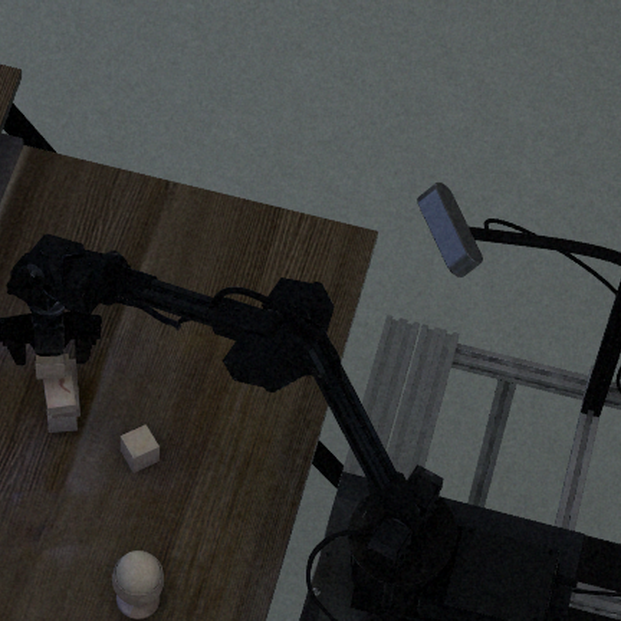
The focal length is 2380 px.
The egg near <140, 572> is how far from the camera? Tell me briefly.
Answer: Approximately 2.26 m.
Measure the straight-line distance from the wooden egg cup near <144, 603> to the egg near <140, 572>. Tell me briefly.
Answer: Around 0.04 m, point to point.
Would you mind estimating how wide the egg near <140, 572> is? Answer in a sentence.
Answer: That'd be about 0.04 m.
